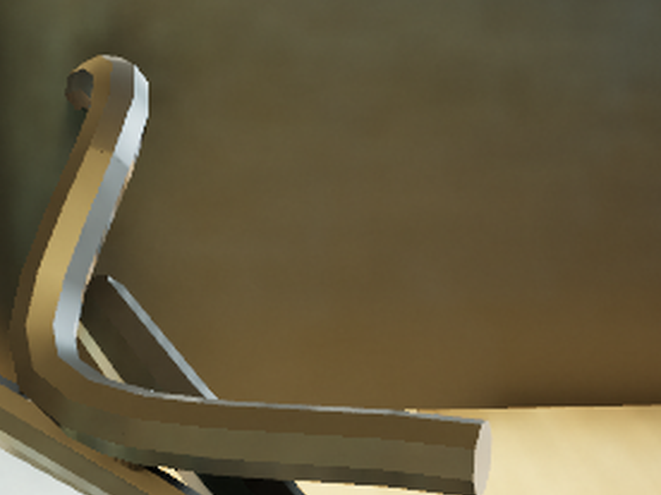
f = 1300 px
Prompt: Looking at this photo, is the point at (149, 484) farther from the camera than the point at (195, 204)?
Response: No.

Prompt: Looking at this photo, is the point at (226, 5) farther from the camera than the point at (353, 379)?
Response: No.

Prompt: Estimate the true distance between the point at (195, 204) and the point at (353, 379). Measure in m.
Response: approx 0.05 metres

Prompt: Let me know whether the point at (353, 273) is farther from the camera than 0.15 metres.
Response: Yes.

